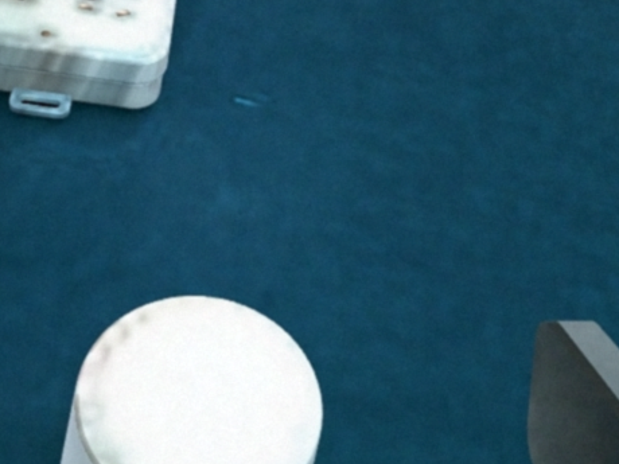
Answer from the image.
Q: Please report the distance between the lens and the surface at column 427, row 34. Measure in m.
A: 0.429 m, roughly.
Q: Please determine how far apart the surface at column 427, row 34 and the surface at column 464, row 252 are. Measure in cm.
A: The distance is about 13.1 cm.
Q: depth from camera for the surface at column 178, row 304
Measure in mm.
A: The depth is 203 mm.
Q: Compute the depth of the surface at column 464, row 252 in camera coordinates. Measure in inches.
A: Depth: 13.7 in.
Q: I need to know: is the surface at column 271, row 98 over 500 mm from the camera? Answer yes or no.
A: no
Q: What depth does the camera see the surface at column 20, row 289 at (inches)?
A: The depth is 11.6 in.
